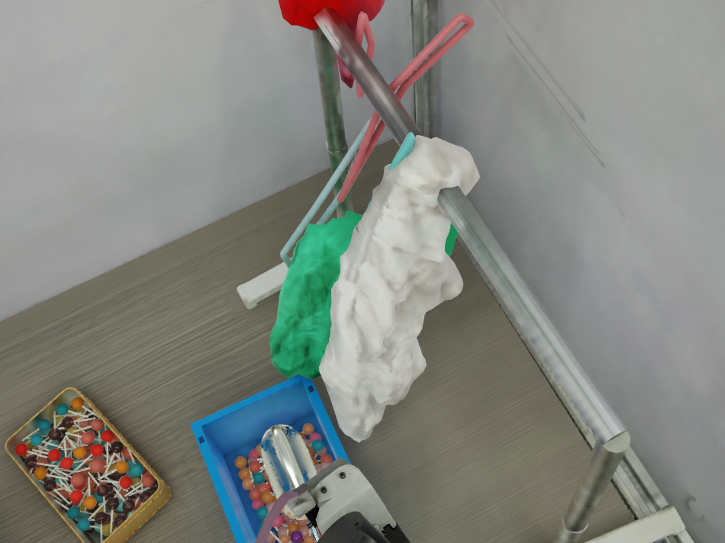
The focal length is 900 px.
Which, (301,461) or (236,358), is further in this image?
(236,358)

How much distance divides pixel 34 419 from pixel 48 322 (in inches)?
6.32

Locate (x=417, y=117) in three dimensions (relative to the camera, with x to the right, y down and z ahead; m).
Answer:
(0.080, -0.223, 1.300)

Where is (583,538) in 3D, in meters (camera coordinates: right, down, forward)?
(0.269, 0.325, 1.098)

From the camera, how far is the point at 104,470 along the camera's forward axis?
1.156m

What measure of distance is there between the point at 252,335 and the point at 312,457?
195mm

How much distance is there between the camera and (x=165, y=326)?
4.132 feet

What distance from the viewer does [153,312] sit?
4.169 ft

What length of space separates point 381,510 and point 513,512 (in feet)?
1.329

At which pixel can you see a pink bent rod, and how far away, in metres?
[439, 55], 0.797 metres

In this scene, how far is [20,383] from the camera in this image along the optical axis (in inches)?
48.72

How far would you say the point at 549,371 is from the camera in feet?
3.971

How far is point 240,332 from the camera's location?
1.248m

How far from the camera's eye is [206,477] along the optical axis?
1.163 m

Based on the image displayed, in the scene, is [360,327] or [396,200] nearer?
[396,200]

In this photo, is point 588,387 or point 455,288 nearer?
point 588,387

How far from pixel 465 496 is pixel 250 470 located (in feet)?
0.893

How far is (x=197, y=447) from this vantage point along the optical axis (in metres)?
1.181
